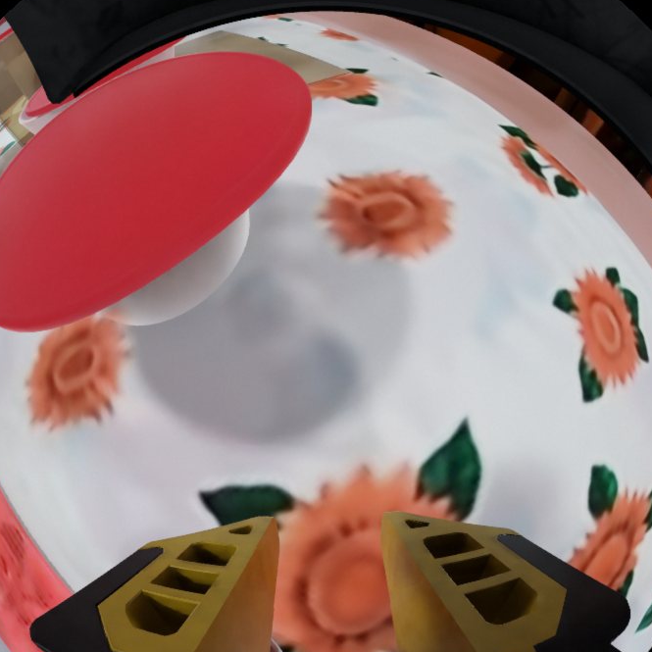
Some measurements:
1. At what distance from the camera does the red-lidded tub near (103, 174) appear?
66 mm
2. At what distance from the camera does the spot at pixel (391, 532) appear?
67 mm
3. At what distance from the camera does the spot at pixel (181, 215) appear?
60 mm
